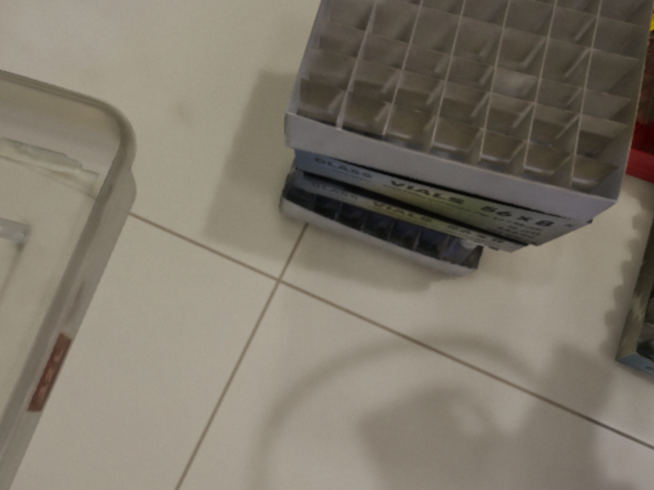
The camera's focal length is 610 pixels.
Looking at this photo, what's the depth of pixel (x=456, y=243)?
[1] 0.866m [2] 1.797m [3] 0.417m [4] 0.201m
[3] 0.417m
Looking at this photo, what's the depth of pixel (x=345, y=162)?
[1] 0.291m [2] 0.154m
[1] 0.291m
Looking at this photo, what's the depth of pixel (x=391, y=44)?
[1] 0.509m [2] 0.281m
[2] 0.281m
Looking at this photo, what's the depth of pixel (x=560, y=113)?
[1] 0.153m [2] 0.270m
[2] 0.270m
